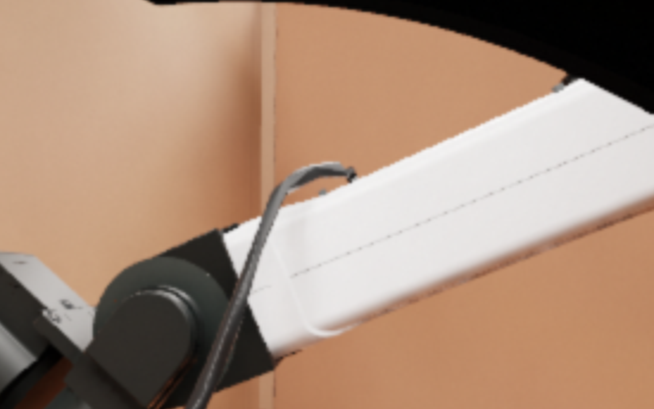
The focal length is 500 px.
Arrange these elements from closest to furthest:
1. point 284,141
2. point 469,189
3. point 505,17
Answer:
1. point 505,17
2. point 469,189
3. point 284,141

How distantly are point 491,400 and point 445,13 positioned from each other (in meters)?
0.855

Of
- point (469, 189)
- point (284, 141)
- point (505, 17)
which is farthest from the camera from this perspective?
point (284, 141)

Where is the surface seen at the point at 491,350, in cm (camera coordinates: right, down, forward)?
(23.8, 22.5, 79.3)

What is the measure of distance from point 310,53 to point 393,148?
239 mm

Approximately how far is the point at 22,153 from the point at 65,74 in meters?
0.103

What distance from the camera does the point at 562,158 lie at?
0.196 metres

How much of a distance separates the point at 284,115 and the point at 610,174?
0.791 meters

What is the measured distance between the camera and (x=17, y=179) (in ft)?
1.347

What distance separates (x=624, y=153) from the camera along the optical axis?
194 mm

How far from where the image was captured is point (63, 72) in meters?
0.476

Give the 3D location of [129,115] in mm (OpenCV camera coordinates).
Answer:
(-236, -104, 574)

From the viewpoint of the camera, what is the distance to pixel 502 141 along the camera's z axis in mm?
199

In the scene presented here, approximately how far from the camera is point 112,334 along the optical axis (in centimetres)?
16.7

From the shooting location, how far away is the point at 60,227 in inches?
17.86

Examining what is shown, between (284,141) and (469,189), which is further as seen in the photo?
(284,141)

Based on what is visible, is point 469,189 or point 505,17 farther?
point 469,189

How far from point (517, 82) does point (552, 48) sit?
2.924ft

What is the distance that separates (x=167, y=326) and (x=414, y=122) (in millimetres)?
759

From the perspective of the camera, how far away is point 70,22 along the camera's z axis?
0.493 m

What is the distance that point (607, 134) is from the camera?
0.195 m

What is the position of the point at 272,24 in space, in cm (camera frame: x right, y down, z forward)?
(-11.4, -33.3, 98.3)
